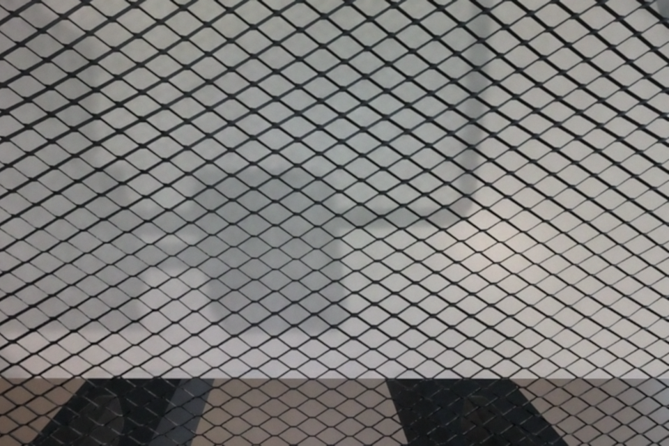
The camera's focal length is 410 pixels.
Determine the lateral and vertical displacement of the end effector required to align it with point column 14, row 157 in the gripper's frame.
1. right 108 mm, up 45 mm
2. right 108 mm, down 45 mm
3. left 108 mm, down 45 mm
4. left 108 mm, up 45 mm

4

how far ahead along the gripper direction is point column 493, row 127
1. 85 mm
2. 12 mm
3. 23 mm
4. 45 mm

1

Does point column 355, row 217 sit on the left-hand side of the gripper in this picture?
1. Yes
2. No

2

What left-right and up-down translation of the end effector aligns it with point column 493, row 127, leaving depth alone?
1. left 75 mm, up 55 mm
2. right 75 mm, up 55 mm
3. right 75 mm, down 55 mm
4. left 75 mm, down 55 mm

2

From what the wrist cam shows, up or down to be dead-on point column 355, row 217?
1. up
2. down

1

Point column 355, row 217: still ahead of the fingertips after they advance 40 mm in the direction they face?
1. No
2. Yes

2

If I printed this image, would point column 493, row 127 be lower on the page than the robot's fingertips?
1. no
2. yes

1

